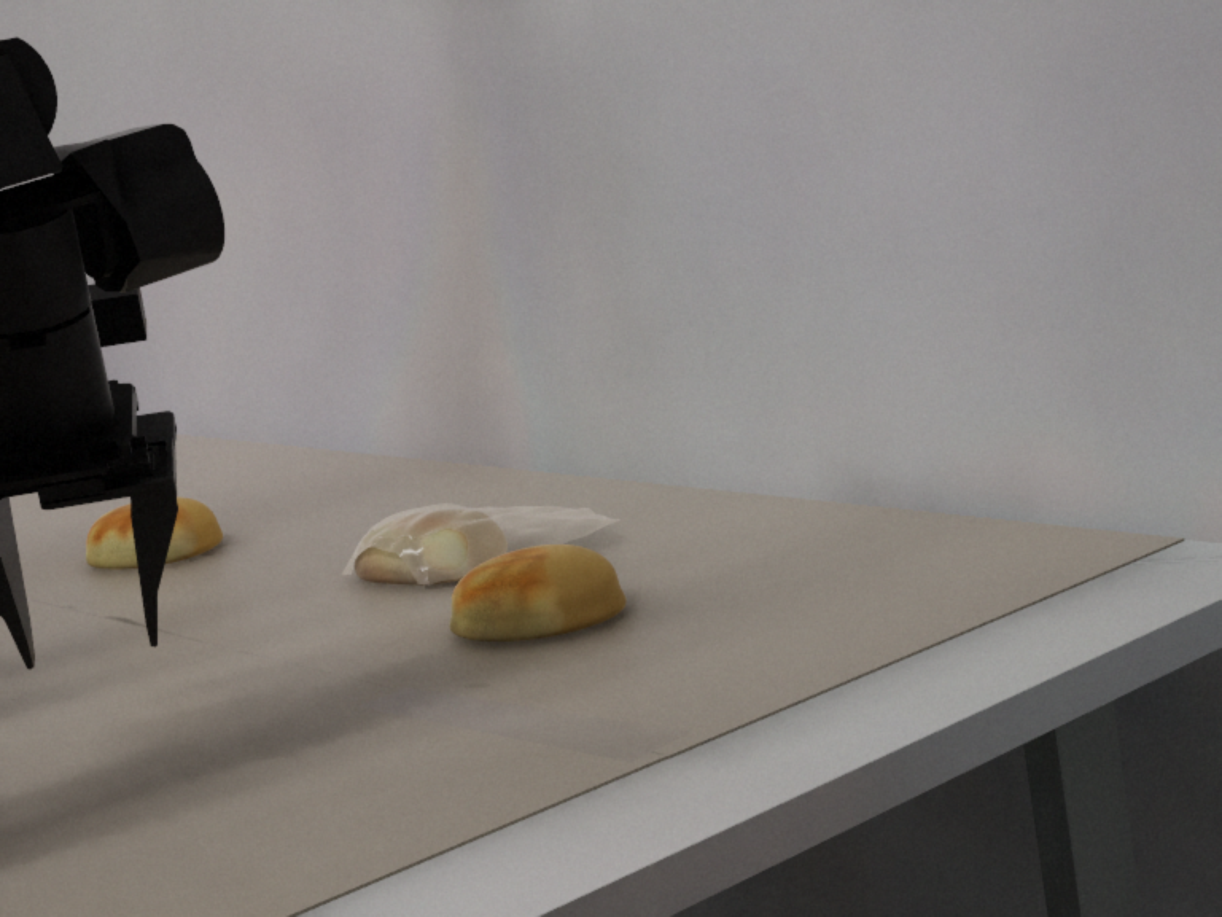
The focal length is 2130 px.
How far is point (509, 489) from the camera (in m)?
1.581
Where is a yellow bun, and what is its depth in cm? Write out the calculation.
Location: (524, 585)
Edges: (452, 606), (617, 579)
Size in pixels = sqrt((617 - 452)^2 + (606 - 579)^2) = 167 px
Physical size: about 9.3 cm
Distance from the camera = focal length * physical size / size in pixels = 2130 * 9.3 / 167 = 118.6 cm
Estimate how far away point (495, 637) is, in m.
1.167
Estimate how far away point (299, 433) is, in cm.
193.9
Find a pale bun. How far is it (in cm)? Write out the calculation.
Location: (431, 538)
Edges: (348, 561), (598, 514)
Size in pixels = sqrt((598 - 348)^2 + (561 - 514)^2) = 254 px
Physical size: about 16.4 cm
Distance from the camera = focal length * physical size / size in pixels = 2130 * 16.4 / 254 = 137.5 cm
